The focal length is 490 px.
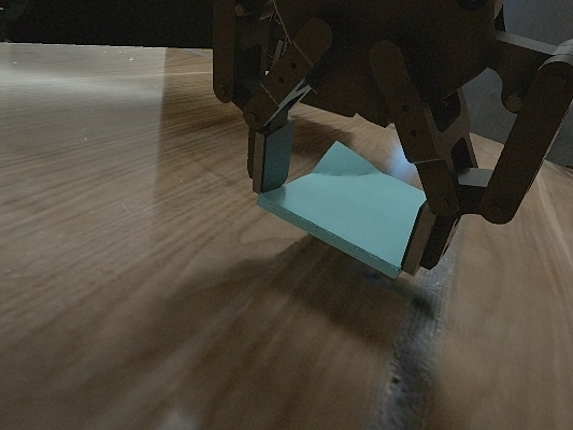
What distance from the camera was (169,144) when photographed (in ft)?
1.214

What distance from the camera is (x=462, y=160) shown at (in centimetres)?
19.2

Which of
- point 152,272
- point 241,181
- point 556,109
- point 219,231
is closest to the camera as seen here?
point 556,109

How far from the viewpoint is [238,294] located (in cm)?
22.3

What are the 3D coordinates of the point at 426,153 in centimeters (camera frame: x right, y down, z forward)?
(4.9, -2.1, 17.1)

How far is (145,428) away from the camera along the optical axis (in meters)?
0.147

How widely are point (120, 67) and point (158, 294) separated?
414 mm

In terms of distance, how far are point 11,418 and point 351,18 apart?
163 mm

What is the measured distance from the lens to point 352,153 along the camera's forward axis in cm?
28.8

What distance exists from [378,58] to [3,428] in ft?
0.513

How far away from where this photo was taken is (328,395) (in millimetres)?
182

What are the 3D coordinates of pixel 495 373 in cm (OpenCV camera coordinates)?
(9.5, 7.3, 22.6)

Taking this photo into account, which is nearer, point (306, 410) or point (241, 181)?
point (306, 410)

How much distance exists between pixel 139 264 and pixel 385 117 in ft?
0.409

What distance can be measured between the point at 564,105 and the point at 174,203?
8.07 inches

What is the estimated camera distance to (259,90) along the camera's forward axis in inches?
8.22

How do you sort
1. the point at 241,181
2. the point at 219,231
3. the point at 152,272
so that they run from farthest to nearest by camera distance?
the point at 241,181 > the point at 219,231 > the point at 152,272

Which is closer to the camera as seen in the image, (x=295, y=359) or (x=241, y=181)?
(x=295, y=359)

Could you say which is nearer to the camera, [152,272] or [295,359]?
[295,359]

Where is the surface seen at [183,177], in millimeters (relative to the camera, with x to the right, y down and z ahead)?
(-68, -24, 322)

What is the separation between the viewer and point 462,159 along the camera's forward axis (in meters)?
0.191

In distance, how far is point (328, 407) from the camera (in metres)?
0.176

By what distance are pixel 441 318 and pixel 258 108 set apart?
0.143 meters
